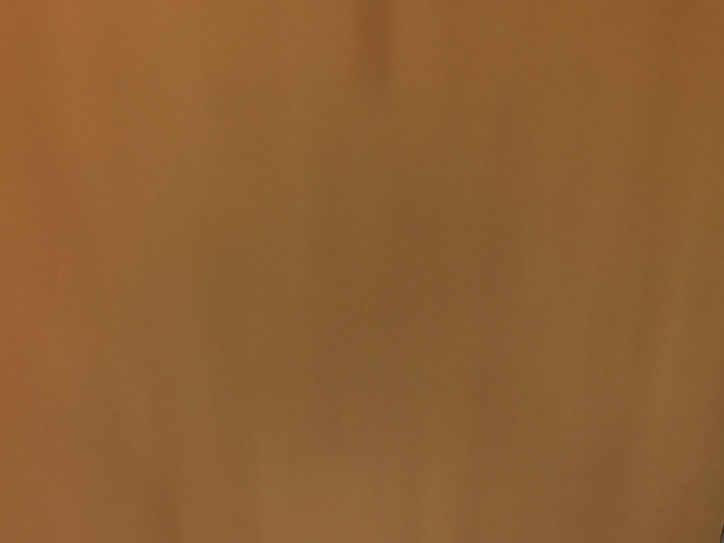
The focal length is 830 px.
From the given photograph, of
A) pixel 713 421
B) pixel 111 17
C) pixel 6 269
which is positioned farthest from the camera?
pixel 713 421

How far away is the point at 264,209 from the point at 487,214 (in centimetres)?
17.8

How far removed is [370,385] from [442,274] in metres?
0.122

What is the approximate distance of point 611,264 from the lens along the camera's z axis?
67.9 centimetres

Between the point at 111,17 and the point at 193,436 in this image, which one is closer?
the point at 111,17

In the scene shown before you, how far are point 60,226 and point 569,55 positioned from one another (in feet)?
1.369

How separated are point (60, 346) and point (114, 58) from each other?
25.5cm

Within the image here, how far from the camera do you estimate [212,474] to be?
2.537ft

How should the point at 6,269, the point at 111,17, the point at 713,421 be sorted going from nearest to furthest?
the point at 111,17 → the point at 6,269 → the point at 713,421

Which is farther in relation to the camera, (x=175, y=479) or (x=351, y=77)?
(x=175, y=479)

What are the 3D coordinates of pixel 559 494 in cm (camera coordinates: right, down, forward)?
(18.4, 20.8, 77.8)

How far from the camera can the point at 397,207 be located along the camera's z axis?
0.661 m

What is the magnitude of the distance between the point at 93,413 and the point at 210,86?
12.51 inches

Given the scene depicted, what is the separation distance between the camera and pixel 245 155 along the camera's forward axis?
645 mm

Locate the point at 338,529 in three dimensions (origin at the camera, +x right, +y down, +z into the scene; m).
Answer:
(-0.023, 0.247, 0.799)

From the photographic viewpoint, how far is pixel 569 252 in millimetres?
675

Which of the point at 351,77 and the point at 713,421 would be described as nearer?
the point at 351,77

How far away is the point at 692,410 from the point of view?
0.738m

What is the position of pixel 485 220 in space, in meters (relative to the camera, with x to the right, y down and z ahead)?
(0.098, -0.041, 0.665)

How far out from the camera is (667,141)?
0.636 meters

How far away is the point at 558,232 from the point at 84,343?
1.342 feet

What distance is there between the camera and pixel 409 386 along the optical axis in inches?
28.77

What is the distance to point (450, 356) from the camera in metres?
0.718
